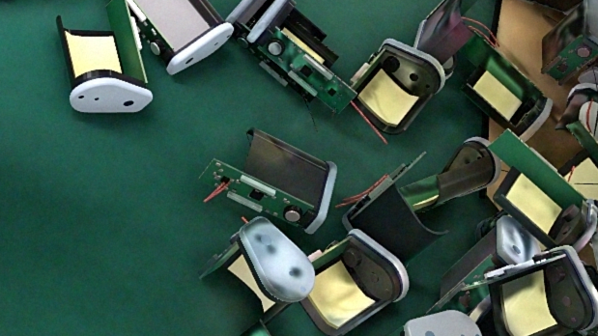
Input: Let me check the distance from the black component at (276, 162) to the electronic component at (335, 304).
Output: 6.5 centimetres
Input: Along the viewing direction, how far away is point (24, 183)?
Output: 50.0 centimetres
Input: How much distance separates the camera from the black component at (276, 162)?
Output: 53.7 centimetres
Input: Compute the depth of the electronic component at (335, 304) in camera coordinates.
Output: 54.1 centimetres
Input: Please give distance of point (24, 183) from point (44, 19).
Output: 8.2 centimetres
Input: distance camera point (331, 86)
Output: 57.5 centimetres
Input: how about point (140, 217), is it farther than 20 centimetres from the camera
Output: Yep
